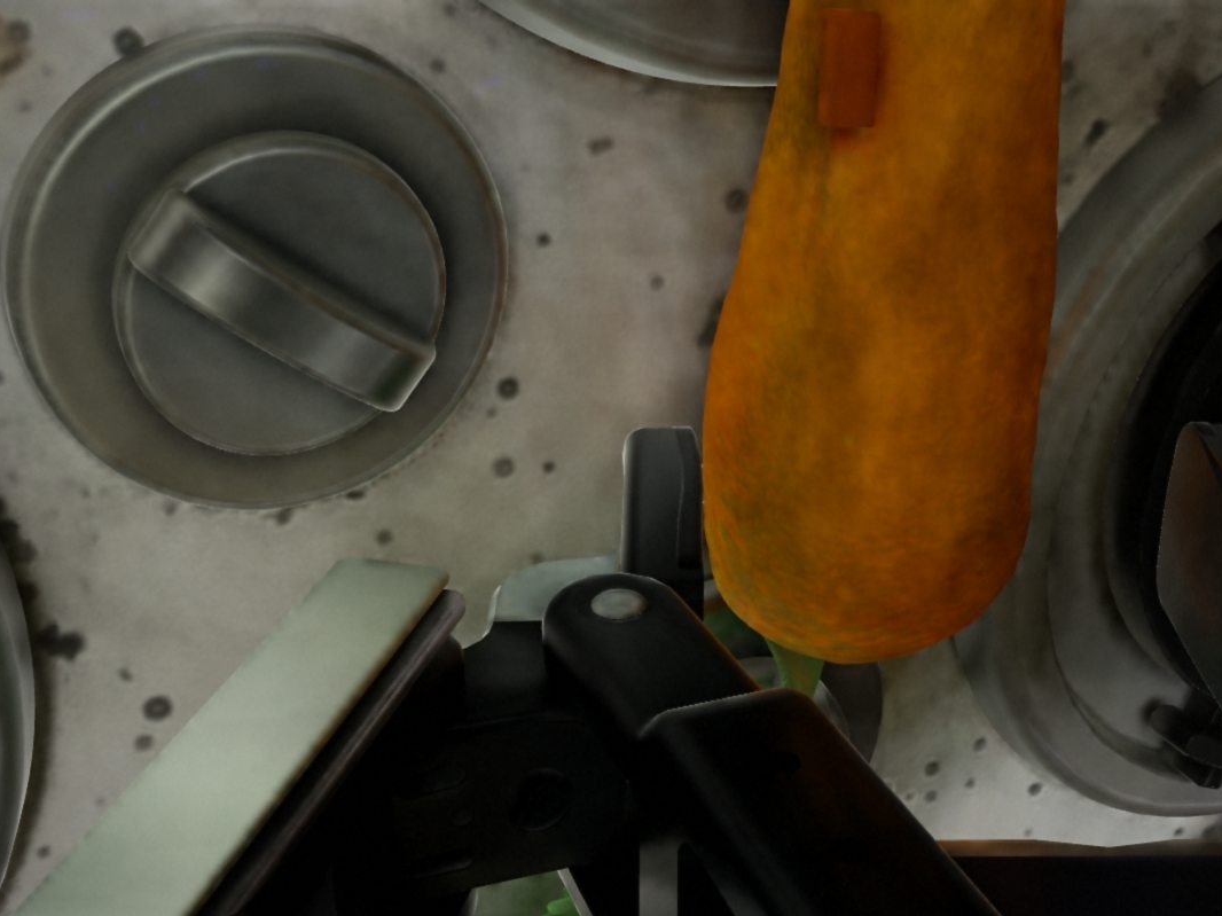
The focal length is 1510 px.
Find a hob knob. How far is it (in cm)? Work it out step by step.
Position in the image: (316, 295)
Endpoints: (128, 364), (429, 216)
Size in the image = √((429 - 128)² + (364 - 216)²) = 335 px
Actual size ≈ 3.4 cm
Depth = focal length · actual size / size in the image = 1510 · 3.4 / 335 = 15.3 cm
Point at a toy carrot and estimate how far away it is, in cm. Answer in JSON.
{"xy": [876, 216], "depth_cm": 14.8}
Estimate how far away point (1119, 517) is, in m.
0.219
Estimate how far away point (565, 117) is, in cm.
17.3
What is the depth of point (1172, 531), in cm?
16.6
